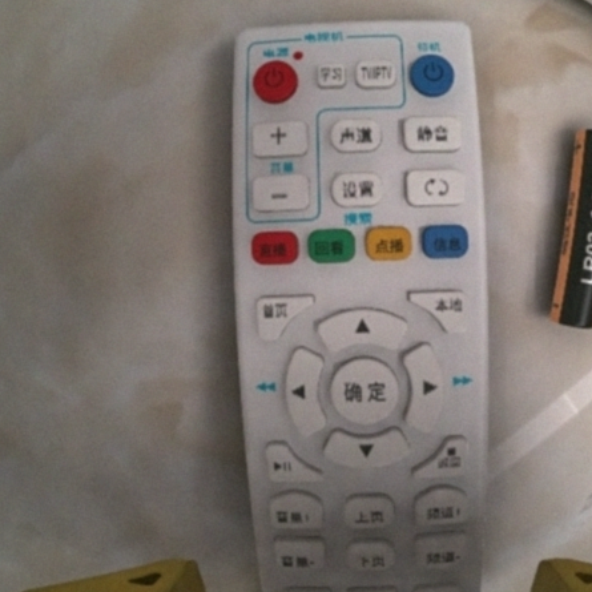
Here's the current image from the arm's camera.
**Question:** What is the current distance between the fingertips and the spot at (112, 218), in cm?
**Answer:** about 10.0 cm

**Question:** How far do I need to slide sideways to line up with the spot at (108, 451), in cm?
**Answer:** 6.6 cm left

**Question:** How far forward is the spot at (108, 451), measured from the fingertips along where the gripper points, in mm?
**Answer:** about 26 mm

